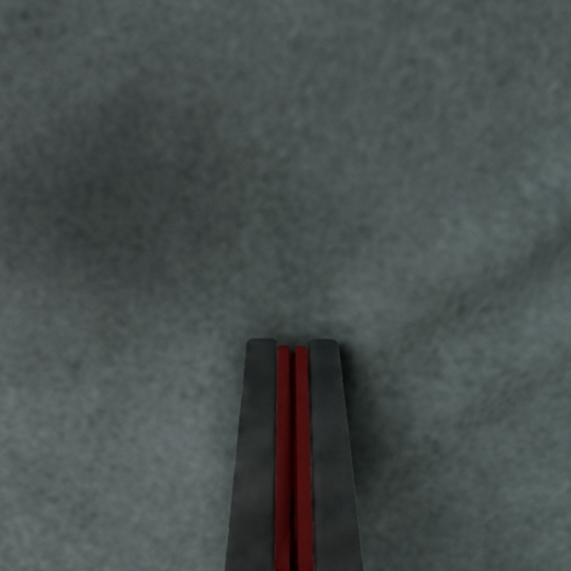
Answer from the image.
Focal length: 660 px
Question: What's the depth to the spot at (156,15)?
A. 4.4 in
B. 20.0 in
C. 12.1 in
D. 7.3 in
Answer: A. 4.4 in

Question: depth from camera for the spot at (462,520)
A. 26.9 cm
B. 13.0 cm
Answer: B. 13.0 cm

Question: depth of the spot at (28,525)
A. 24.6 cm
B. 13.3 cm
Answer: B. 13.3 cm

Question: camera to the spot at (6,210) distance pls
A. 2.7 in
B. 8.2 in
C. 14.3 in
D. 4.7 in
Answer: D. 4.7 in

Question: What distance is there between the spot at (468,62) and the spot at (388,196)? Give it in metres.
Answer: 0.026 m

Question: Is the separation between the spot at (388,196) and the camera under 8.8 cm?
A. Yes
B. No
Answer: B. No

